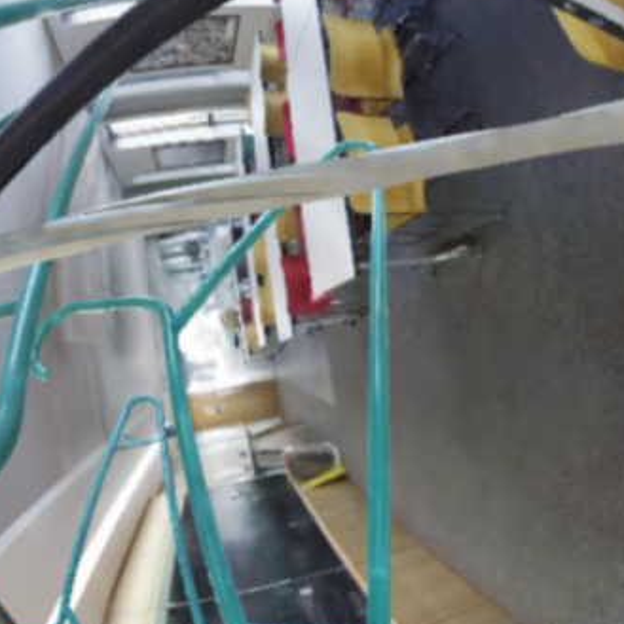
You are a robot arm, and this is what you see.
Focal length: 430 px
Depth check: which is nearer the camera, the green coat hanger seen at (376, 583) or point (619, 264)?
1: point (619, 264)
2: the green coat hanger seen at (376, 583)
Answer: 2
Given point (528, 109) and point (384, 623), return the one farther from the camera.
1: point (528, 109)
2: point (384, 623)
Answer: 1
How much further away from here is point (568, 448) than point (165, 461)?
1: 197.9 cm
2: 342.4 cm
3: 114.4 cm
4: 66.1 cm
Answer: 3
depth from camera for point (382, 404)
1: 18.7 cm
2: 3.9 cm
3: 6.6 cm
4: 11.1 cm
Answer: 1
